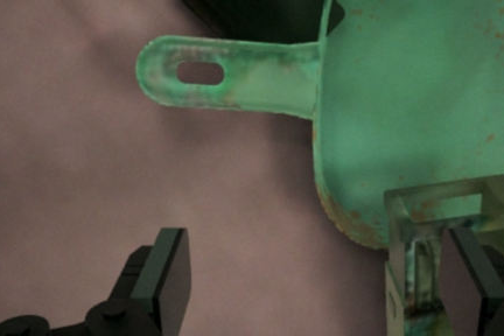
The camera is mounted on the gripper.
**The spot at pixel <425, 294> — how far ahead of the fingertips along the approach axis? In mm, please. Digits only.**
67

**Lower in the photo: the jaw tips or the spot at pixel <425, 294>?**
the spot at pixel <425, 294>

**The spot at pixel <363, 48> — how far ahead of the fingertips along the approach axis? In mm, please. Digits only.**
141

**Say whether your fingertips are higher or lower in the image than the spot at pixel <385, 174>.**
lower

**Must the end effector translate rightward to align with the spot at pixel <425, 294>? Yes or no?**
yes

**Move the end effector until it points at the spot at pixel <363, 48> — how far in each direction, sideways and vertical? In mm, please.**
right 27 / up 32

